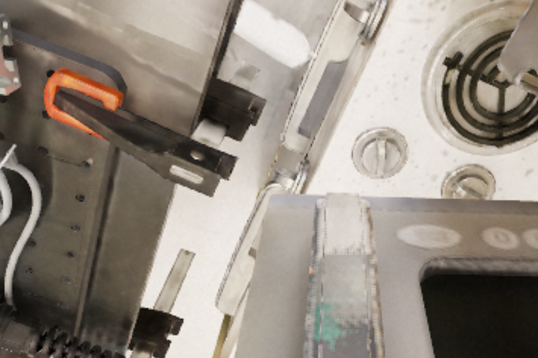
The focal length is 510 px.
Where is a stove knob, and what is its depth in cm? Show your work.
Pixel: (381, 158)
Edge pixels: (365, 169), (393, 141)
Size in pixels = √((393 - 365)² + (169 - 141)²) = 40 px
Actual size ≈ 3.7 cm
Distance = focal length · actual size / size in pixels = 510 · 3.7 / 40 = 47.2 cm
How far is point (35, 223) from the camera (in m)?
0.33
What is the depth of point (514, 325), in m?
0.18
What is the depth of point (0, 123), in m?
0.30
